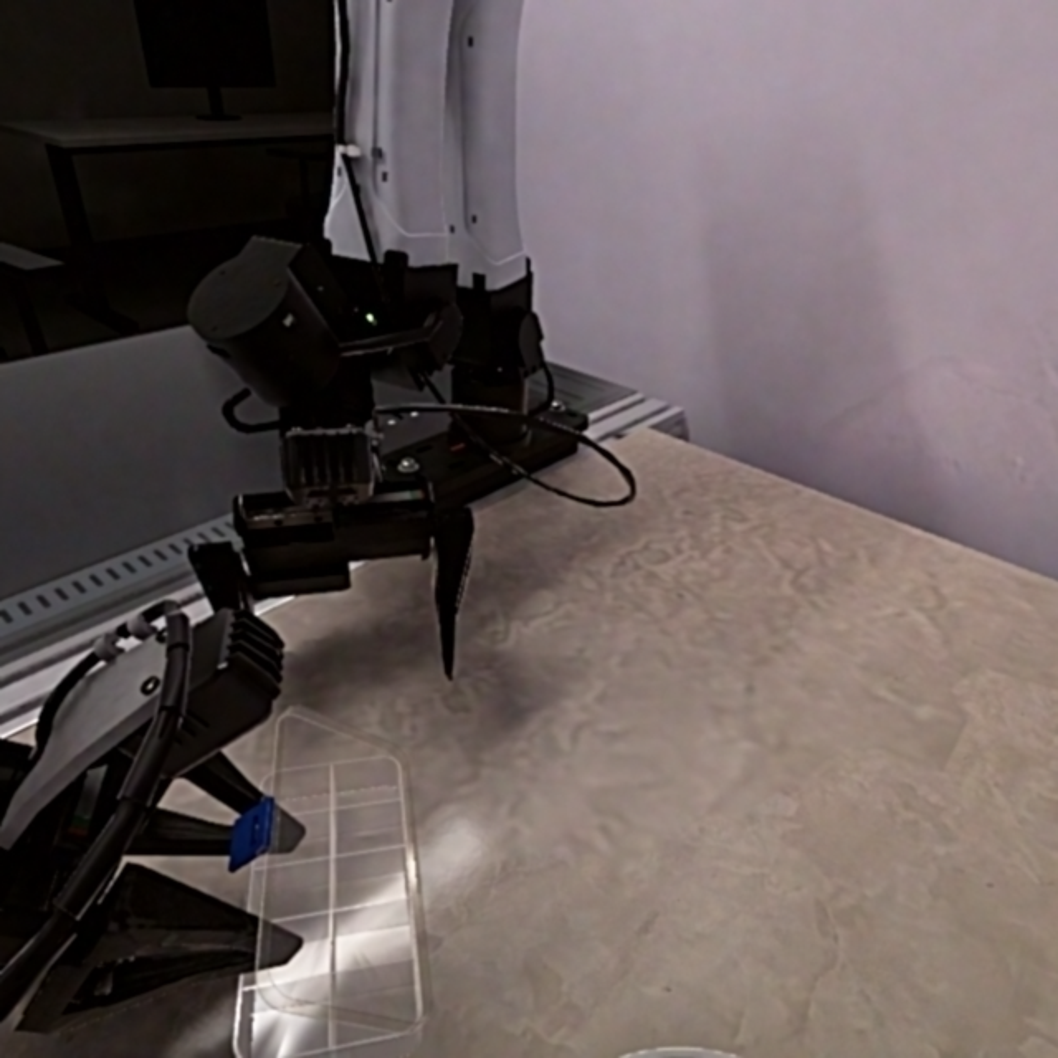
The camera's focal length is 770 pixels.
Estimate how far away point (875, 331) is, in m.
0.646
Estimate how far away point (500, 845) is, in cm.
35.6
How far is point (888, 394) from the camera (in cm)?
65.8
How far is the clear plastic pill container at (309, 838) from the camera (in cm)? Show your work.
Actual span ≈ 7.1 cm
Edge pixels: (248, 884), (421, 880)
Span in pixels = √((421 - 248)² + (884 - 880)²) = 173 px
Depth = focal length · actual span / span in pixels = 770 · 7.1 / 173 = 31.6 cm
